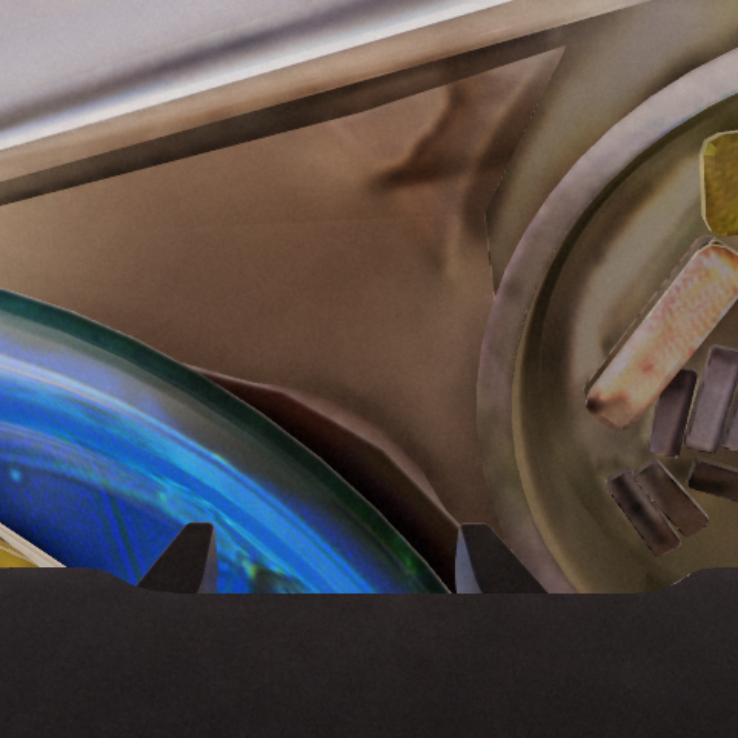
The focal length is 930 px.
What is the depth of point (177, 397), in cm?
19.4
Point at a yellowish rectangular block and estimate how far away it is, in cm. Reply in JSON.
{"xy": [729, 188], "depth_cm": 25.0}
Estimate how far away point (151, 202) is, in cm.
30.9
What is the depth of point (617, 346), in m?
0.279
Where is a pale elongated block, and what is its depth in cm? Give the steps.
Position in the image: (681, 308)
Edge pixels: (599, 421), (732, 249)
Size in the image = √((732 − 599)² + (421 − 249)²) = 217 px
Actual size ≈ 5.9 cm
Distance = focal length × actual size ÷ size in the image = 930 × 5.9 ÷ 217 = 25.3 cm
